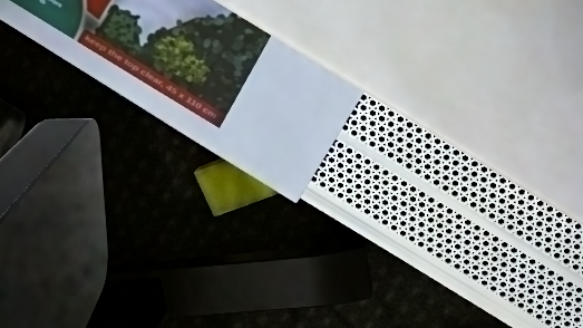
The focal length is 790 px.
Input: For alignment with the spot at pixel <559, 22>, what lateral step should the arm take?
1) 54 millimetres right
2) 54 millimetres left
Output: 1
Input: Distance of the spot at pixel <559, 22> from the lens?
1) 776 millimetres
2) 188 millimetres
3) 382 millimetres
Output: 2
